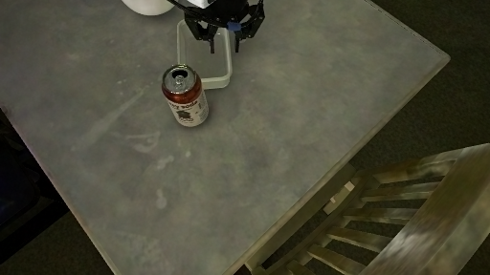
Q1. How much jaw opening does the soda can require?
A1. Side to side, the width of the soda can is about 2.5 in.

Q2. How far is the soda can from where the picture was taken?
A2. The soda can has a depth from the camera of 19.3 in.

